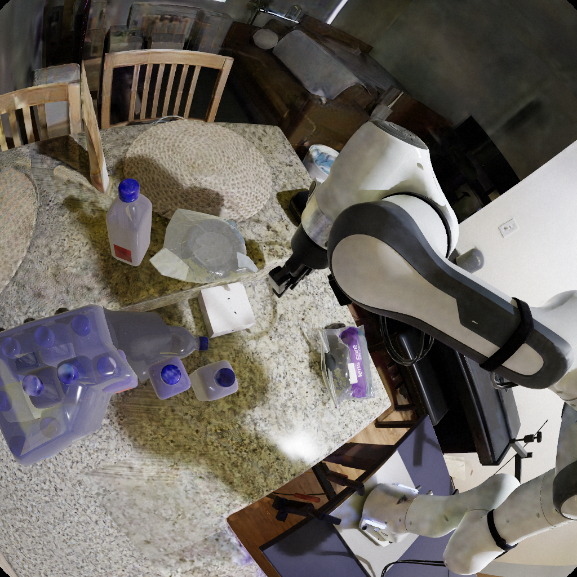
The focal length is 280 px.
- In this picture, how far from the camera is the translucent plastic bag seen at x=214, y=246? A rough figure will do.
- 51 centimeters.
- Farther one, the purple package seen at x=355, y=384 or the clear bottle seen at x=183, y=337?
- The purple package.
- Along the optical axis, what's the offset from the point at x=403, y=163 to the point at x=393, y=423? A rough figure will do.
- 128 centimeters.
